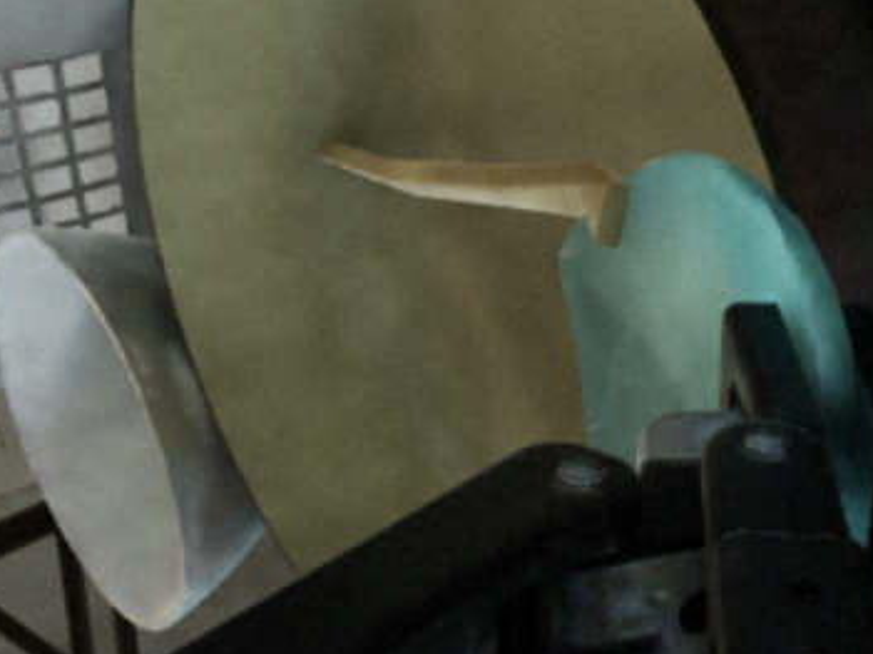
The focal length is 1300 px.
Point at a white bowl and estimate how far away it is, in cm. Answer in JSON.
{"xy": [152, 560], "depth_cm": 52.9}
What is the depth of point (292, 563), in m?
0.423
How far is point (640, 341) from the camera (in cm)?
22.8
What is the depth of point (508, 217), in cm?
38.8
